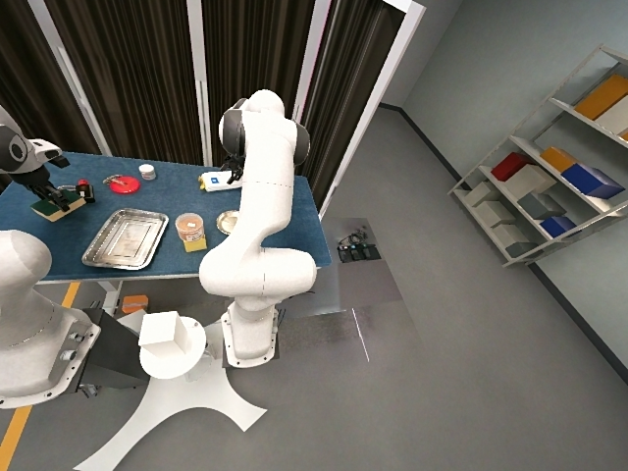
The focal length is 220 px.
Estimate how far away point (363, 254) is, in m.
2.084
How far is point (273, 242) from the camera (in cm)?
97.1
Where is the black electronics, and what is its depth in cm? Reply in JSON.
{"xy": [356, 253], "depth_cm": 204.0}
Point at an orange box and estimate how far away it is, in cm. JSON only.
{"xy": [128, 302], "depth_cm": 127.1}
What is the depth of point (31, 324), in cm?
46.0
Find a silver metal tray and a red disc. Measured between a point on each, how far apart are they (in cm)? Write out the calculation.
Silver metal tray: pixel (126, 249), depth ≈ 77.3 cm
Red disc: pixel (126, 186), depth ≈ 90.5 cm
Gap in the image plane ≈ 27.1 cm
Depth gap = 90.5 - 77.3 = 13.2 cm
Distance = sqrt(gap in the image plane^2 + depth gap^2) = sqrt(27.1^2 + 13.2^2) = 30.1 cm
